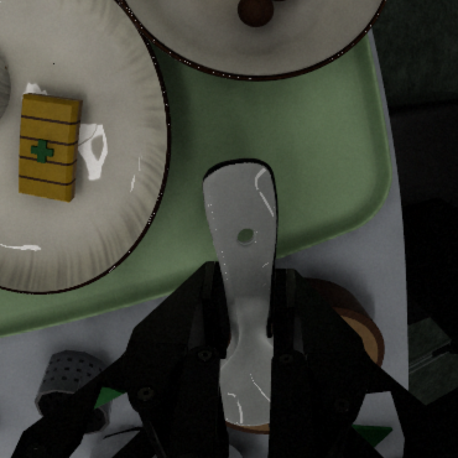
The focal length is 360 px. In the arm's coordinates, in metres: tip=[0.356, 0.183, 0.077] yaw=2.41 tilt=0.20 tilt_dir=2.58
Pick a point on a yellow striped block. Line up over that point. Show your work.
Yellow striped block: at (58, 114)
Spot straight below the gripper: (220, 198)
Offset right in the picture ≈ -0.083 m
Offset up in the picture ≈ 0.058 m
Picture right, in the arm's axes = (cos(yaw), sin(yaw)) = (cos(2.41), sin(2.41)) = (-0.744, 0.668)
Picture up, in the arm's axes = (-sin(yaw), cos(yaw)) = (-0.668, -0.744)
Move = offset right · picture right + offset up · picture up = -0.083 · (-0.744, 0.668) + 0.058 · (-0.668, -0.744) = (0.023, -0.099) m
Goal = tip + move = (0.356, 0.183) + (0.023, -0.099) = (0.379, 0.084) m
Length of the move = √(0.023² + (-0.099)²) = 0.102 m
Lined up before moving (within 0.02 m)? 0.102 ≥ 0.02, so no
